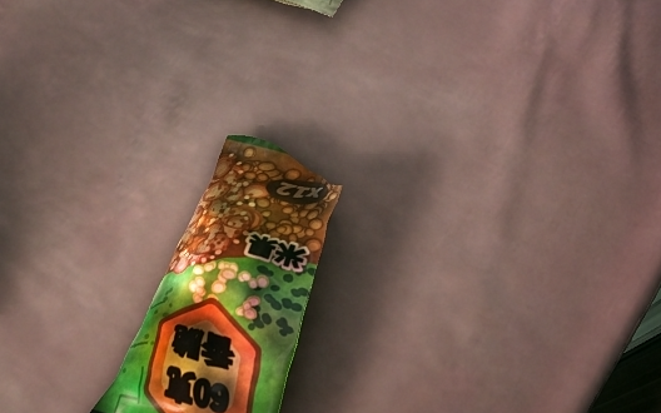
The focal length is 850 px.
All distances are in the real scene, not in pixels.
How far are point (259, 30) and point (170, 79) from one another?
70 mm

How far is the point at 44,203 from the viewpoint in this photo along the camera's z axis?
0.521 m

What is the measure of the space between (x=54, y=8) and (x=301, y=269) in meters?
0.258

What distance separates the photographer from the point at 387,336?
1.653 feet

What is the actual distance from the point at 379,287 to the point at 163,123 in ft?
0.569

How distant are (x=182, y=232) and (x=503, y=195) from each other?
0.669 feet

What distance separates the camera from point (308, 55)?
0.572 m

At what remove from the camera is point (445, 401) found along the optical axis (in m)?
0.492

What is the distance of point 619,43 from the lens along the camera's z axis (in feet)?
1.929

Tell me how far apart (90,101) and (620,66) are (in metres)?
0.356

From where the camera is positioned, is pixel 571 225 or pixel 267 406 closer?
pixel 267 406

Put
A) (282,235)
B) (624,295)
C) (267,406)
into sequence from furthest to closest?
(624,295)
(282,235)
(267,406)

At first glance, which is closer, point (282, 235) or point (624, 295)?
point (282, 235)

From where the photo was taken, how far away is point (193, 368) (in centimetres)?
45.9

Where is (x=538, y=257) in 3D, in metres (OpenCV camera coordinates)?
(0.130, 0.032, 0.529)

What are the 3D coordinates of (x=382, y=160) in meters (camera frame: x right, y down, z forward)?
(0.033, -0.029, 0.546)

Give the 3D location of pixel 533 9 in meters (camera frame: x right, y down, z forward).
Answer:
(0.143, -0.138, 0.594)

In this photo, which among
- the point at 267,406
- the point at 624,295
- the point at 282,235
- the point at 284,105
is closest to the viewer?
the point at 267,406

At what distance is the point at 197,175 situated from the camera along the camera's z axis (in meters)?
0.533

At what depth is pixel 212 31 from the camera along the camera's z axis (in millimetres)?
573

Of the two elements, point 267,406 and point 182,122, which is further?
point 182,122

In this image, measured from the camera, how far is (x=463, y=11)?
592 millimetres

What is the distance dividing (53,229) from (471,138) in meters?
0.270
